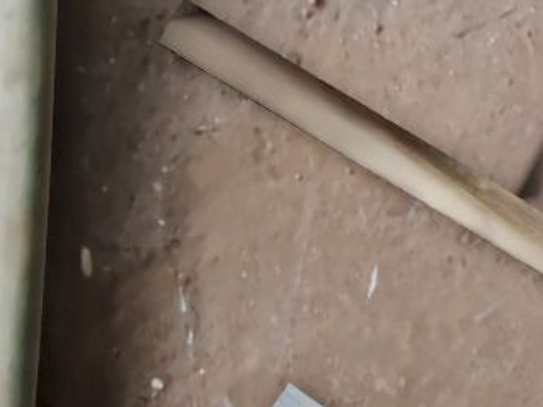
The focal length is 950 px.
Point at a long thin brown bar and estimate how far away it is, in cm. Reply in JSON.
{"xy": [209, 50], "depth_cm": 43.5}
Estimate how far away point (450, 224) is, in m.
0.43
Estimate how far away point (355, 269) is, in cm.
43.5
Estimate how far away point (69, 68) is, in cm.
43.4
